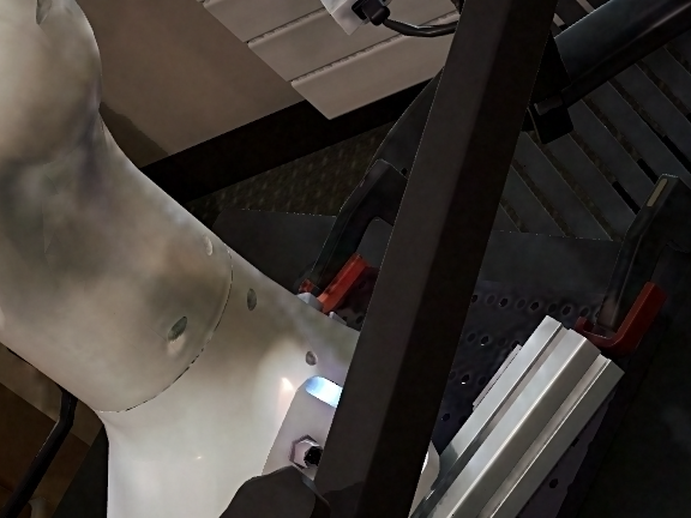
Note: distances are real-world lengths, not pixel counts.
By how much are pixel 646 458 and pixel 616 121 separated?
2.263 feet

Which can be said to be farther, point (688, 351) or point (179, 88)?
point (179, 88)

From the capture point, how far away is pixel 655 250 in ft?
4.146

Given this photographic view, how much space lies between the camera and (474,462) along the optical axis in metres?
1.228

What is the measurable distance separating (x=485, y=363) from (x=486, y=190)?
678 millimetres

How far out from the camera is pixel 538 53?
26.80 inches

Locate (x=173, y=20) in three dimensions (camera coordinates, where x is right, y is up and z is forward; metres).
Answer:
(-0.204, 0.282, 2.772)

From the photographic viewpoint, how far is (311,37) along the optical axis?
255.5 cm

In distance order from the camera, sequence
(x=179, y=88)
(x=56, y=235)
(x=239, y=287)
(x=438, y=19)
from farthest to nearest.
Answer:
(x=179, y=88) > (x=438, y=19) > (x=239, y=287) > (x=56, y=235)

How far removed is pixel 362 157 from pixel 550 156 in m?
0.312

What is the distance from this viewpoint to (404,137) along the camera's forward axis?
198.4 centimetres

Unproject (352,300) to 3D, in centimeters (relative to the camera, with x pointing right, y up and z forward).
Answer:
(0.4, -2.5, 144.1)

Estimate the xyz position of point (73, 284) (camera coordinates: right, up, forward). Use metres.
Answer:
(-0.130, -0.012, 1.118)

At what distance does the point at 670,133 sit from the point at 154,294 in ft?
2.554

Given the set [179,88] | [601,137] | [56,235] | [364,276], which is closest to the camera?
[56,235]

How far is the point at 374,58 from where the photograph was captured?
2.565 metres

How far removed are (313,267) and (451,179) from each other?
81.5 centimetres

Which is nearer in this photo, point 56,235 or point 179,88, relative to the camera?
point 56,235

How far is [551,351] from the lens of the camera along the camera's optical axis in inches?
49.18

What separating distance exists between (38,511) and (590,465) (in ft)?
3.937

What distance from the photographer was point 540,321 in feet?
4.314

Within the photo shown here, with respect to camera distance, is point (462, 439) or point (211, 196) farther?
point (211, 196)

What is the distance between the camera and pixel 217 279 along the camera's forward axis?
46.33 inches
